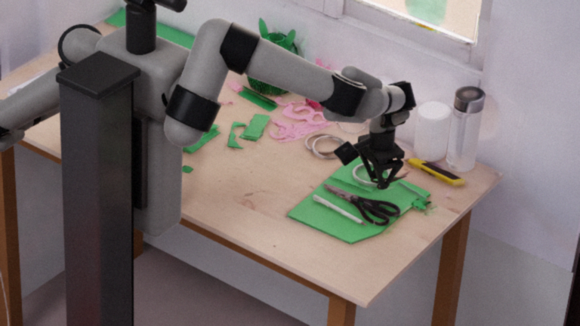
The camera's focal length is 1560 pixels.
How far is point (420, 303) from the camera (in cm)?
400.1
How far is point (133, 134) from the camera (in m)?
3.08
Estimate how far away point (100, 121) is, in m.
2.95
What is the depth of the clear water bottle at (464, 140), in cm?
367.7
